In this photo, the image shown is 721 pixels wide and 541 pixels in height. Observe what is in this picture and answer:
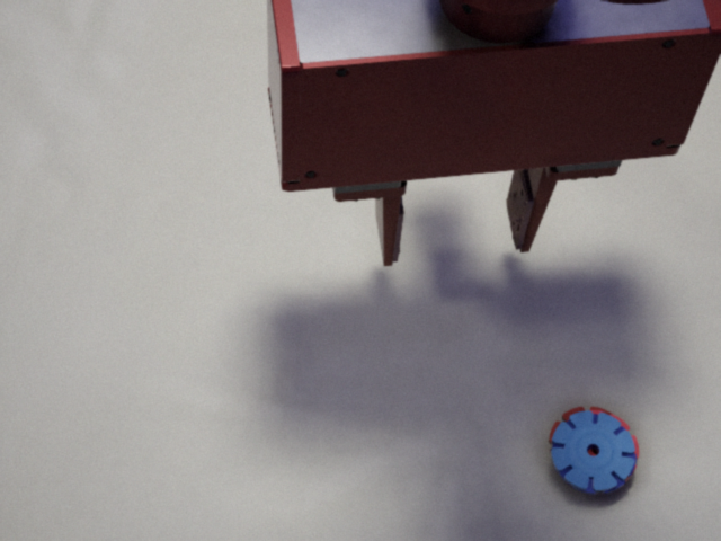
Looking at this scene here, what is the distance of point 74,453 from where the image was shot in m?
0.622

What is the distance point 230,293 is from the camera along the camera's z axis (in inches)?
25.82

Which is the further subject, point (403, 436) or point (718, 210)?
point (718, 210)

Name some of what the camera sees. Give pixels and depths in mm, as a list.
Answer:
- blue snowflake block (567, 437): 620 mm

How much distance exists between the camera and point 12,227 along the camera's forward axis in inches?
26.23

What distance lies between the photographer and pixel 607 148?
1.809 ft

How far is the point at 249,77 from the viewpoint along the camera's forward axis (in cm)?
70.4

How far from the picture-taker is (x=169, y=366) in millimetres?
640

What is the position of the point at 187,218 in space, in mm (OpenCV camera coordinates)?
(-73, -22, 671)

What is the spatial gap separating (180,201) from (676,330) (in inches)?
8.44

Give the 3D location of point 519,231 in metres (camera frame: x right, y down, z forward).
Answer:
(0.062, -0.015, 0.620)

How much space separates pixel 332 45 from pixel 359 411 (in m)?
0.192

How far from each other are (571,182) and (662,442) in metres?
0.122

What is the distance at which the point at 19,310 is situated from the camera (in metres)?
0.649

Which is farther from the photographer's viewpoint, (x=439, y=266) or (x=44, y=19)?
(x=44, y=19)

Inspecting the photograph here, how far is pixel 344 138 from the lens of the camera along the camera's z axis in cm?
52.2

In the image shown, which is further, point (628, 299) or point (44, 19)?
point (44, 19)

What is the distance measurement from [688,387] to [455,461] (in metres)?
0.101
